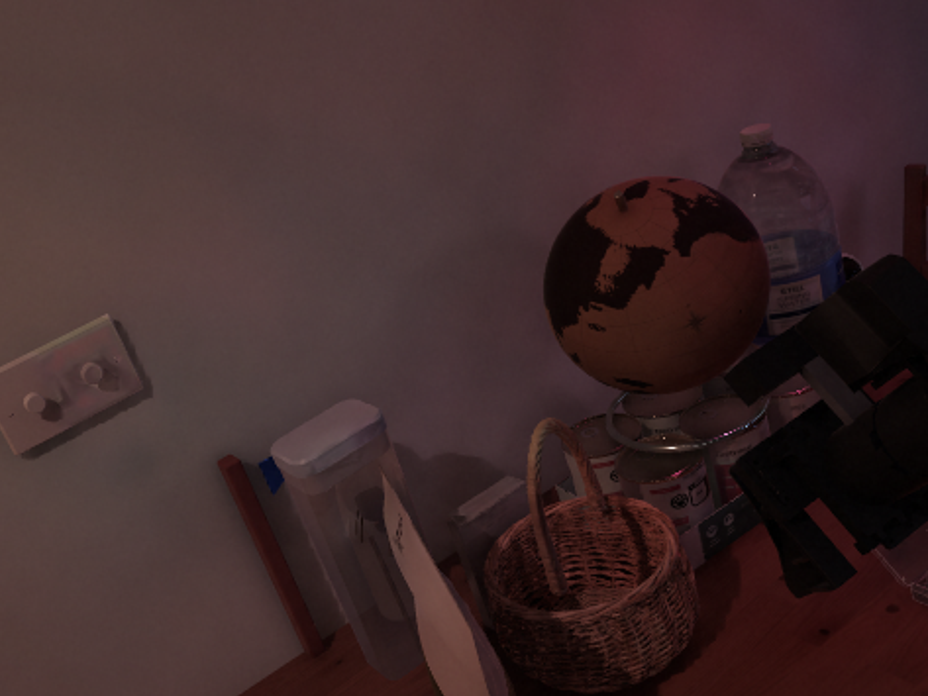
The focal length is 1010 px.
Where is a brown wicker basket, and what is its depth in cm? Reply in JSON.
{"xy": [666, 600], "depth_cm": 98.3}
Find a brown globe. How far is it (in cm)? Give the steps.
Pixel: (654, 326)
Opposite edges: (545, 314), (764, 314)
Size in the image = 764 - 545 = 219 px
True size ≈ 22.8 cm
Depth = focal length * true size / size in the image = 1010 * 22.8 / 219 = 105.2 cm
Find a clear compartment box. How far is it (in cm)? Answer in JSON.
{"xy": [925, 549], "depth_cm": 101.3}
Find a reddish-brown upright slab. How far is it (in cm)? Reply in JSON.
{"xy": [242, 483], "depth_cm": 113.0}
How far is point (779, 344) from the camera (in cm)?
65.4
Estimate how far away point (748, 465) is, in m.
0.672
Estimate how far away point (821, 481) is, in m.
0.652
